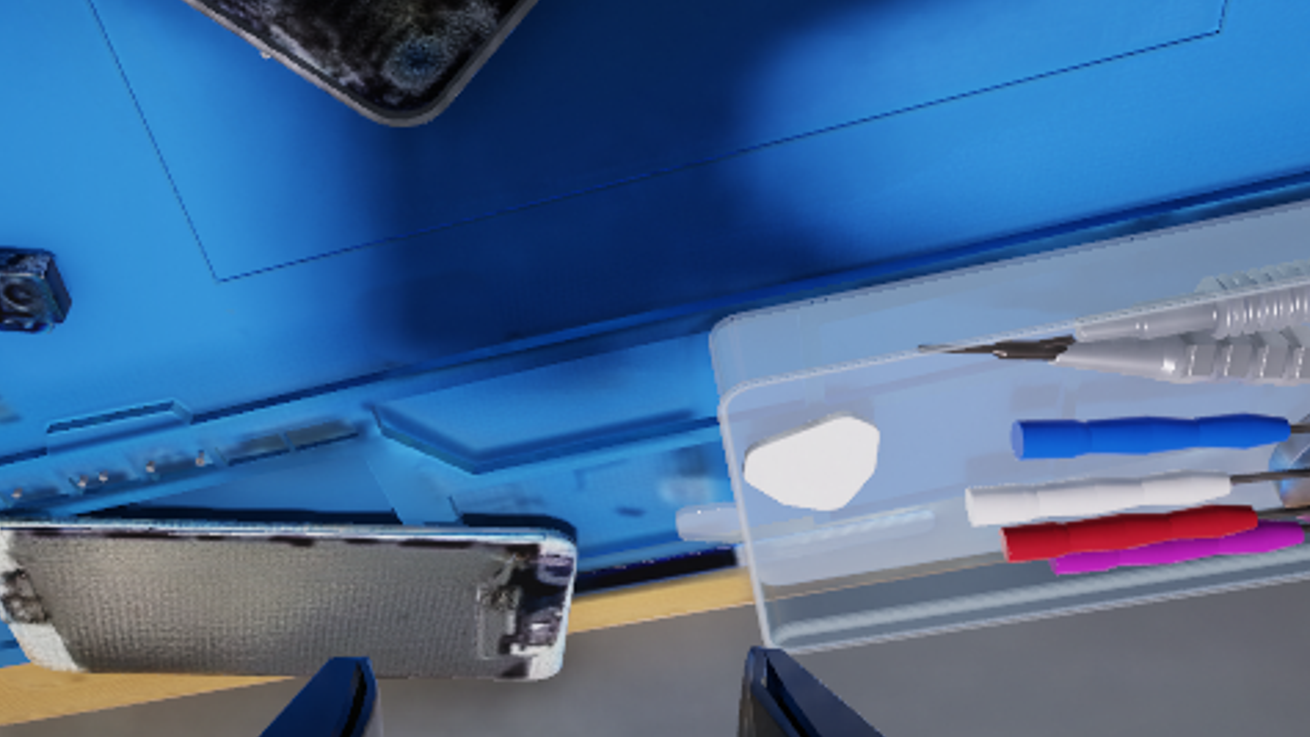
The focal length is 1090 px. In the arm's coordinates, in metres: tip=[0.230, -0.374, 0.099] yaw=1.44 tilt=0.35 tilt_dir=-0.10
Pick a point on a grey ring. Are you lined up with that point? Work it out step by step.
Grey ring: pixel (1297, 454)
Where the gripper would land: (539, 143)
Offset right in the picture ≈ 0.167 m
Offset up in the picture ≈ -0.071 m
Picture right, in the arm's axes = (cos(yaw), sin(yaw)) = (cos(1.44), sin(1.44)) = (0.130, 0.991)
Picture up, in the arm's axes = (-sin(yaw), cos(yaw)) = (-0.991, 0.130)
Move = offset right × picture right + offset up × picture up = 0.167 × (0.130, 0.991) + (-0.071) × (-0.991, 0.130) = (0.092, 0.156) m
New position = tip + move = (0.230, -0.374) + (0.092, 0.156) = (0.322, -0.218) m
Length of the move = √(0.092² + 0.156²) = 0.181 m
Lined up (within 0.02 m)? 0.181 ≥ 0.02, so no
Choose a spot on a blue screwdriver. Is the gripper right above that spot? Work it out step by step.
Blue screwdriver: pixel (1041, 434)
Where the gripper would land: (539, 143)
Offset right in the picture ≈ 0.108 m
Offset up in the picture ≈ -0.063 m
Picture right, in the arm's axes = (cos(yaw), sin(yaw)) = (cos(1.44), sin(1.44)) = (0.130, 0.991)
Picture up, in the arm's axes = (-sin(yaw), cos(yaw)) = (-0.991, 0.130)
Move = offset right × picture right + offset up × picture up = 0.108 × (0.130, 0.991) + (-0.063) × (-0.991, 0.130) = (0.076, 0.099) m
New position = tip + move = (0.230, -0.374) + (0.076, 0.099) = (0.306, -0.275) m
Length of the move = √(0.076² + 0.099²) = 0.125 m
Lined up (within 0.02 m)? 0.125 ≥ 0.02, so no
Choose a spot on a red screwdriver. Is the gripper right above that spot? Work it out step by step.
Red screwdriver: pixel (1192, 525)
Where the gripper would land: (539, 143)
Offset right in the picture ≈ 0.152 m
Offset up in the picture ≈ -0.093 m
Picture right, in the arm's axes = (cos(yaw), sin(yaw)) = (cos(1.44), sin(1.44)) = (0.130, 0.991)
Picture up, in the arm's axes = (-sin(yaw), cos(yaw)) = (-0.991, 0.130)
Move = offset right × picture right + offset up × picture up = 0.152 × (0.130, 0.991) + (-0.093) × (-0.991, 0.130) = (0.112, 0.139) m
New position = tip + move = (0.230, -0.374) + (0.112, 0.139) = (0.342, -0.235) m
Length of the move = √(0.112² + 0.139²) = 0.179 m
Lined up (within 0.02 m)? 0.179 ≥ 0.02, so no
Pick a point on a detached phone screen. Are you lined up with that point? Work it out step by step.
Detached phone screen: pixel (450, 625)
Where the gripper would land: (539, 143)
Offset right in the picture ≈ -0.021 m
Offset up in the picture ≈ -0.149 m
Picture right, in the arm's axes = (cos(yaw), sin(yaw)) = (cos(1.44), sin(1.44)) = (0.130, 0.991)
Picture up, in the arm's axes = (-sin(yaw), cos(yaw)) = (-0.991, 0.130)
Move = offset right × picture right + offset up × picture up = -0.021 × (0.130, 0.991) + (-0.149) × (-0.991, 0.130) = (0.145, -0.040) m
New position = tip + move = (0.230, -0.374) + (0.145, -0.040) = (0.375, -0.414) m
Length of the move = √(0.145² + (-0.040)²) = 0.150 m
Lined up (within 0.02 m)? 0.150 ≥ 0.02, so no
